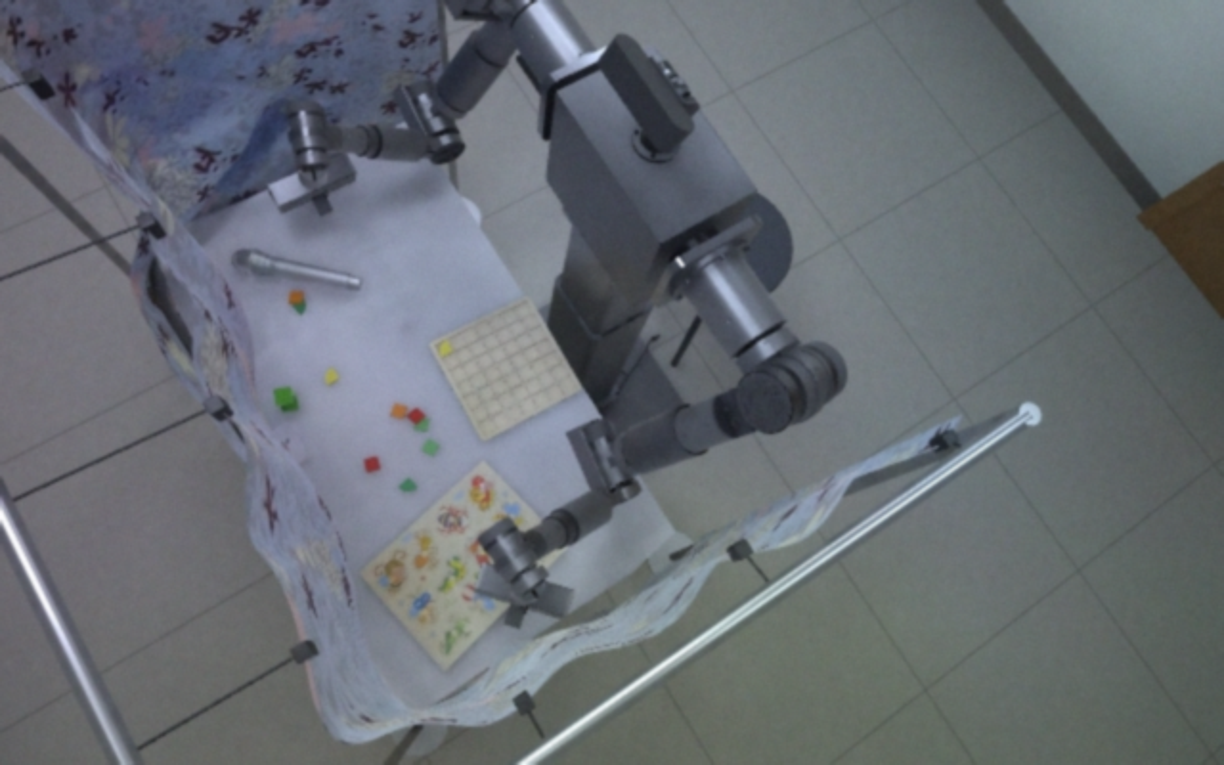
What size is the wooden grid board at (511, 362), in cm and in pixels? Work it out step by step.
Actual span ≈ 22.1 cm
Edges: (455, 393), (554, 340)
Span in pixels = √((554 - 455)² + (393 - 340)²) = 112 px
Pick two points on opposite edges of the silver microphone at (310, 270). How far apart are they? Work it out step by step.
Actual span ≈ 23.9 cm
Edges: (231, 259), (361, 278)
Span in pixels = √((361 - 231)² + (278 - 259)²) = 131 px
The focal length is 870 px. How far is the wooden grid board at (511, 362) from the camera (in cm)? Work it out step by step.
Distance = focal length · actual span / span in pixels = 870 · 22.1 / 112 = 171.7 cm
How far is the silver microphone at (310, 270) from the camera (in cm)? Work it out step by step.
Distance = focal length · actual span / span in pixels = 870 · 23.9 / 131 = 158.7 cm
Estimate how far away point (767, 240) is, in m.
2.179
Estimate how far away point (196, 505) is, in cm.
227.0
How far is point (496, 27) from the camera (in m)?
1.483
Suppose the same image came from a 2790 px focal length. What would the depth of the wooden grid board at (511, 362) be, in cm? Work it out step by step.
Distance = focal length · actual span / span in pixels = 2790 · 22.1 / 112 = 550.5 cm
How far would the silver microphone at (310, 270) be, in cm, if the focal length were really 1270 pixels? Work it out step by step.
Distance = focal length · actual span / span in pixels = 1270 · 23.9 / 131 = 231.7 cm
